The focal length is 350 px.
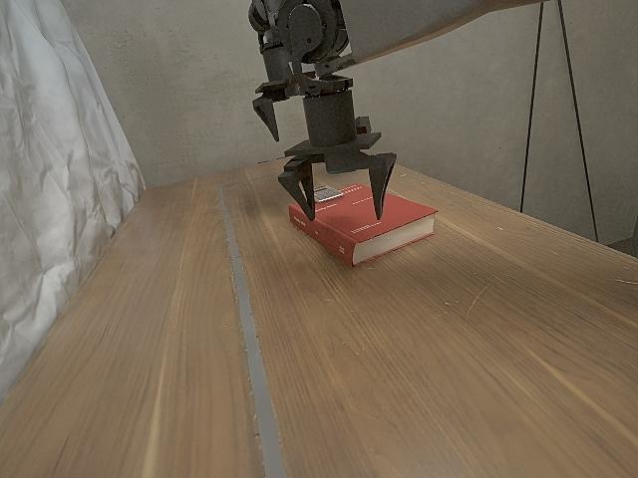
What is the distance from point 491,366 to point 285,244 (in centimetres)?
38.9

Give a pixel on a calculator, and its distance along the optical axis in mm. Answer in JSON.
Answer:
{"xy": [328, 194], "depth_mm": 689}

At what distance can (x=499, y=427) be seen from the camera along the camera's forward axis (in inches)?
10.48

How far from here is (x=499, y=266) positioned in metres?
0.45

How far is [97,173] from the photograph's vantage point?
870 millimetres

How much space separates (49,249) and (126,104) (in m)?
0.74

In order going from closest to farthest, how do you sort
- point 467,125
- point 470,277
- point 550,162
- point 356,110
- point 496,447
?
point 496,447
point 470,277
point 356,110
point 467,125
point 550,162

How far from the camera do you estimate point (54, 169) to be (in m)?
0.64

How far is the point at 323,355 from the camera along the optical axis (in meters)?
0.36

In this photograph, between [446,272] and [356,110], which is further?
[356,110]

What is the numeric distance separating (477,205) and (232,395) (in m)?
0.52

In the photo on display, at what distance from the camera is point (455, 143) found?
58.03 inches

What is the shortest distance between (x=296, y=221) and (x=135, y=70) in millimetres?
839

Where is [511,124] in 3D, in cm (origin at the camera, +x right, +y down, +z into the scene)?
(83.2, -49.2, 151.1)

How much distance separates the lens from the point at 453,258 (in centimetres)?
48.9

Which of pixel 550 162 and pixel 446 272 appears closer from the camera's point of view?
pixel 446 272

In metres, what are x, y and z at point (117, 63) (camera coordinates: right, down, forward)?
(-0.620, -0.540, 1.075)

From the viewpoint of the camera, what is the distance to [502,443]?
0.26 meters
